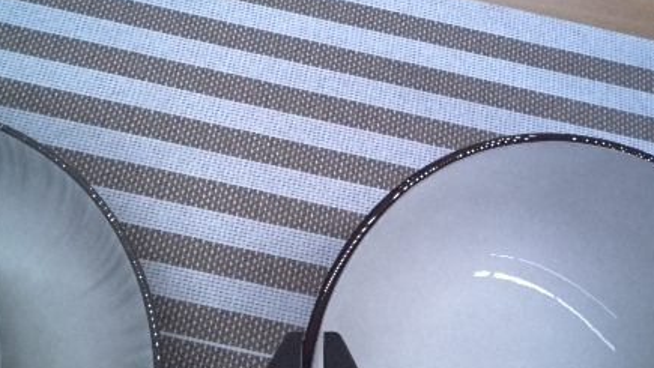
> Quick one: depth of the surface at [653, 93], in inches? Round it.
I'd estimate 9 in.
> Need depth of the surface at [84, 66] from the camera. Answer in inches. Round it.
About 8 in from the camera.
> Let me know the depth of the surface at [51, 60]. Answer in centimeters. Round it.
I'd estimate 20 cm.
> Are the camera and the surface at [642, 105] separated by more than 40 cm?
No
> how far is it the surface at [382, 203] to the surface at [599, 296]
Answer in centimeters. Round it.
Somewhere around 9 cm.
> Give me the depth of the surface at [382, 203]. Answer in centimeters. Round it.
Somewhere near 11 cm.
